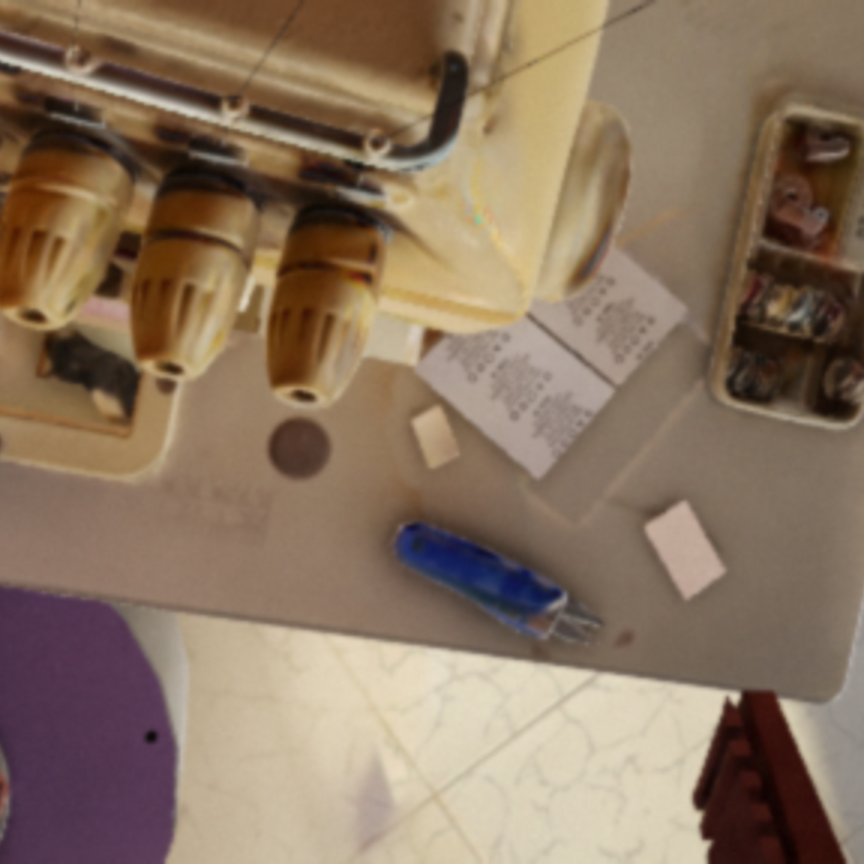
**Question:** how far to the point at (640, 358) from the fingertips
[centimeters] A rough figure will do. Answer in a sentence.
**Answer:** The Euclidean distance from the gripper fingertips to the point at (640, 358) is 33 cm.

**Question:** The distance from the gripper fingertips to the point at (604, 115) is what (centimeters)? A rough figure will do. Answer in a sentence.
**Answer:** Distance from the claw tips to the point at (604, 115) is estimated at 23 cm.

**Question:** Forward gap along the tool axis between gripper tips and the point at (106, 313) (centimeters)? A rough figure will do. Answer in a sentence.
**Answer:** In the gripper's forward direction, the gap from the tips to the point at (106, 313) measures 22 cm.

**Question:** is the point at (106, 313) left of the jaws
**Answer:** yes

